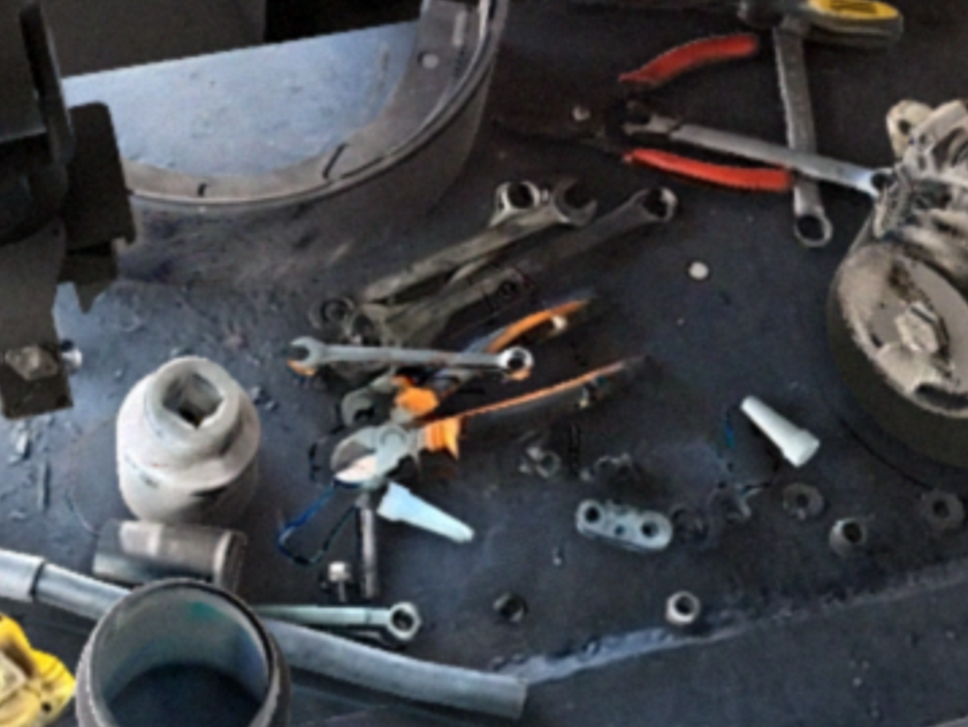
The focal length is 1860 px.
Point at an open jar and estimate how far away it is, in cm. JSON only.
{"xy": [183, 684], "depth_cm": 81.1}
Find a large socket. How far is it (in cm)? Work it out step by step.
Location: (185, 448)
Endpoints: (117, 443), (259, 443)
Span in the image = 259 - 117 = 142 px
True span ≈ 6.3 cm
Distance from the camera = focal length × true span / span in the image = 1860 × 6.3 / 142 = 82.5 cm
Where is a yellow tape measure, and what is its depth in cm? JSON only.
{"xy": [1, 676], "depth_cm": 78.1}
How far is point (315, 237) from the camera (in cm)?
89.5
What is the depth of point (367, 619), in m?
0.832
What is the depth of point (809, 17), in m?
0.987
